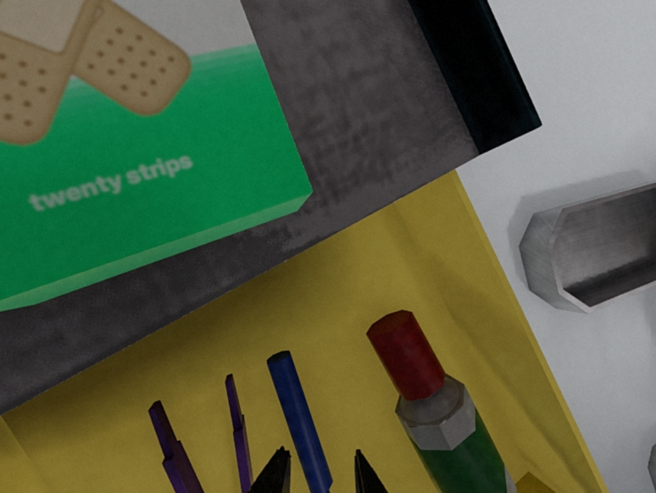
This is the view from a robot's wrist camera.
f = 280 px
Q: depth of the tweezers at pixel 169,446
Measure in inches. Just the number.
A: 4.4
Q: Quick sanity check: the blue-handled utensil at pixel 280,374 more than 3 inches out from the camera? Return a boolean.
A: true
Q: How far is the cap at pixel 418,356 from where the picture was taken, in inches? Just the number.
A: 4.7
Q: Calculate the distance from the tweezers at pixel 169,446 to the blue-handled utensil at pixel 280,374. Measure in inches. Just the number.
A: 1.9
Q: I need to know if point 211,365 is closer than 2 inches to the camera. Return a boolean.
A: false
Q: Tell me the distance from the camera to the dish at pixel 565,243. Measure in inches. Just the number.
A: 7.1
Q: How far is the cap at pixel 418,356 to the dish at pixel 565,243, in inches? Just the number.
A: 5.3
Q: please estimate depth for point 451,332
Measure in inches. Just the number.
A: 6.1
